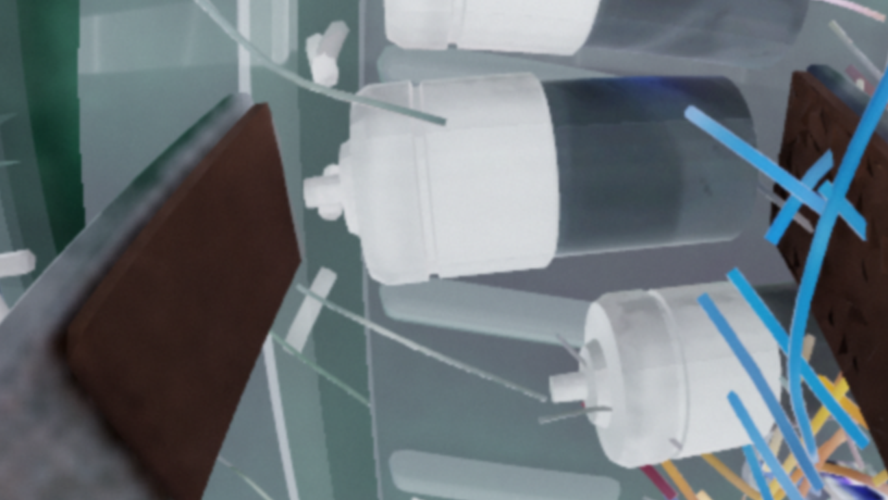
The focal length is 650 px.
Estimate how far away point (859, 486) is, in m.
0.108
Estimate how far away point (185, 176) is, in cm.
6.3
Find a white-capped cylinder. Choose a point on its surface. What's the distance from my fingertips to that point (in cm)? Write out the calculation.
Where the fingertips would meet: at (531, 159), depth ~ 8.6 cm
White-capped cylinder: at (541, 176), depth ~ 7.5 cm
Ahead = object depth - fingertip depth = 7.5 - 8.6 = -1.1 cm
Right of the fingertips ~ 0.1 cm
Down from the fingertips ~ 0.4 cm
Straight-line distance = sqrt(ahead**2 + right**2 + down**2) = sqrt((-1.1)**2 + 0.1**2 + 0.4**2) = 1.2 cm
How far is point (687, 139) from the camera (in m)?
0.078
